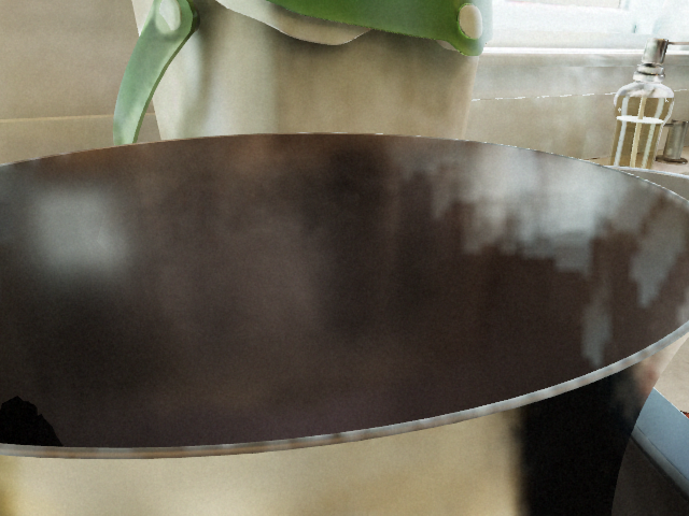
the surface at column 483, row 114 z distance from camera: 76.8 cm.
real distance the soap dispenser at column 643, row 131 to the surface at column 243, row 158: 79.8 cm.
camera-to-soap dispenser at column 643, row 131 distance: 74.5 cm.
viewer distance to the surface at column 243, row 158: 8.7 cm.
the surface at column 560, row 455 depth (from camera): 2.8 cm.
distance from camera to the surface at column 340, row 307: 9.5 cm.
